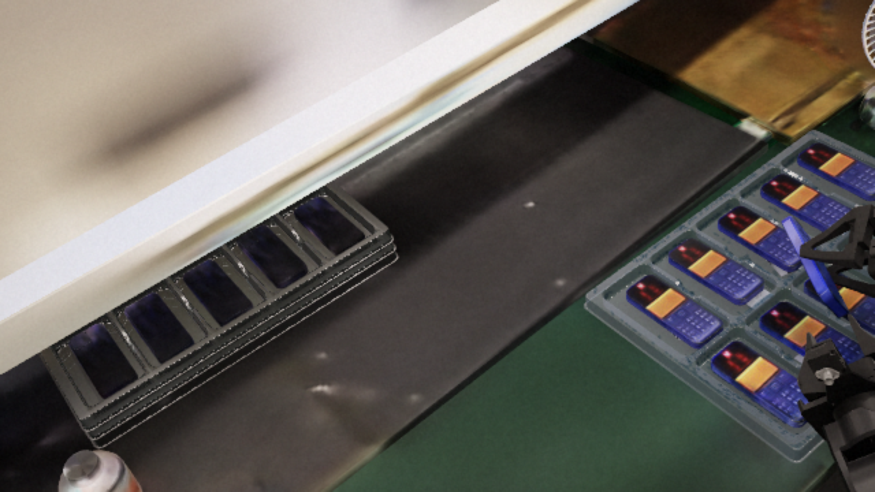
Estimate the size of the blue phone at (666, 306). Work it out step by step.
Real size ≈ 12.8 cm
Edge pixels: (633, 284), (712, 337)
Size in pixels = √((712 − 633)² + (337 − 284)²) = 95 px
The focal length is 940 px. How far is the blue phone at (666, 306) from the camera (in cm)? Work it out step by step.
Distance from the camera = focal length × real size ÷ size in pixels = 940 × 12.8 ÷ 95 = 126.7 cm
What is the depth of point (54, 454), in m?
1.187
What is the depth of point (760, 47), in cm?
157.1
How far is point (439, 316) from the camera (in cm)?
125.3
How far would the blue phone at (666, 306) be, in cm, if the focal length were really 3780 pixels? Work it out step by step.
Distance from the camera = focal length × real size ÷ size in pixels = 3780 × 12.8 ÷ 95 = 509.3 cm
